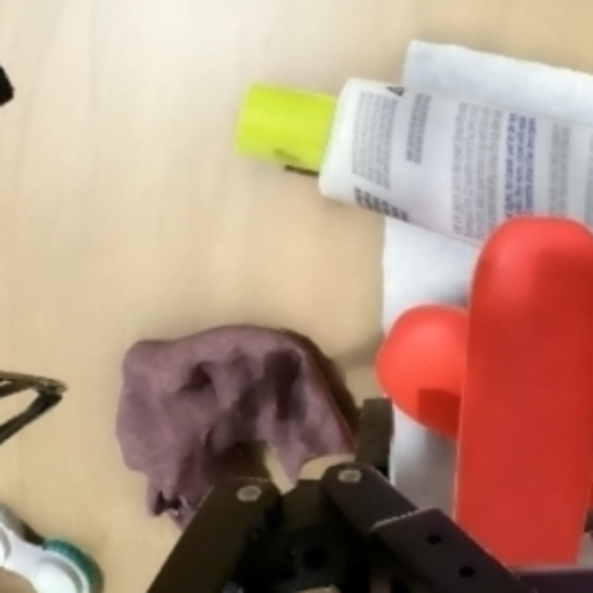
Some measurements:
The distance from the white tube at (375,152) to the red case at (558,375) is eight centimetres.
The photo places the red case at (558,375) at a depth of sixteen centimetres.
A string stretched from the point at (337,132) to the point at (473,175) would measure four centimetres.
Between the point at (170,224) and the white tube at (375,152), the one that comes first in depth is the white tube at (375,152).
